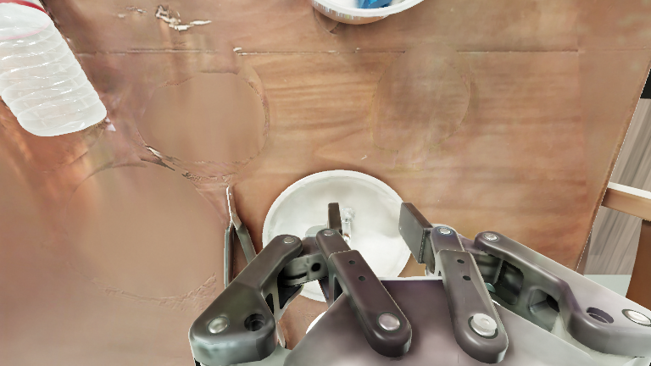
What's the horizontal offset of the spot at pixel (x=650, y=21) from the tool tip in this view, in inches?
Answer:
11.9 inches to the right
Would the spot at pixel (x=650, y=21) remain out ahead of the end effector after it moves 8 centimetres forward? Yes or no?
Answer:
Yes
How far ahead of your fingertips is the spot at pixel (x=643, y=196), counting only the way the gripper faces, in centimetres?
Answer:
Approx. 12.5 centimetres
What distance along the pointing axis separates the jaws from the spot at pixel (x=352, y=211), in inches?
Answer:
Approx. 5.0 inches
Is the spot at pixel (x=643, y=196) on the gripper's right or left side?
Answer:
Right
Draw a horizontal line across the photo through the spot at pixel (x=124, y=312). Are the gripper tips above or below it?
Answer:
Above
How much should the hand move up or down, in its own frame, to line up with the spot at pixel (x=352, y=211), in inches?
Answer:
2.3 inches down
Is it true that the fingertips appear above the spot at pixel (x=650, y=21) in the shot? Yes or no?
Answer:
No
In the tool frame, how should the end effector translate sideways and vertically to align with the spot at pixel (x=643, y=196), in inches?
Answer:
13.8 inches to the right and 1.6 inches down
